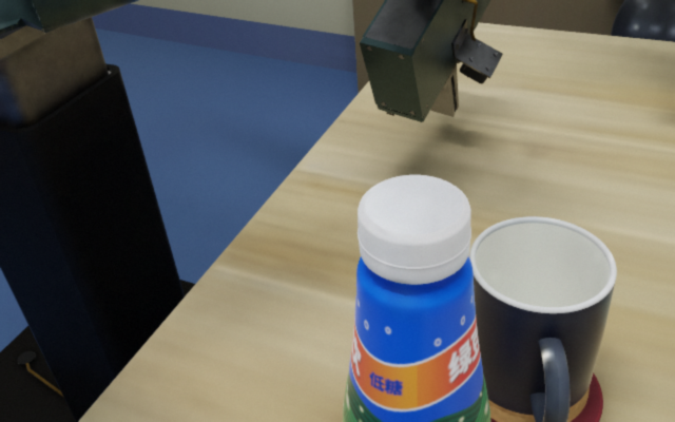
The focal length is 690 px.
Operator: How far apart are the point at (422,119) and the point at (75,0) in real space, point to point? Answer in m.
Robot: About 0.313 meters, straight-line.
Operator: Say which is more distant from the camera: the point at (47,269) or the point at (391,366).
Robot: It's the point at (47,269).
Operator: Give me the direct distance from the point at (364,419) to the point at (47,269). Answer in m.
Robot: Roughly 0.539 meters in a straight line.
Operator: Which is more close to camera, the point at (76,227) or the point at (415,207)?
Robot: It's the point at (415,207).
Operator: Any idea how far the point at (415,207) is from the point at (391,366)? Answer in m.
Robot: About 0.066 meters apart.
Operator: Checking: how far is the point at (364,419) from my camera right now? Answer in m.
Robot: About 0.295 meters.
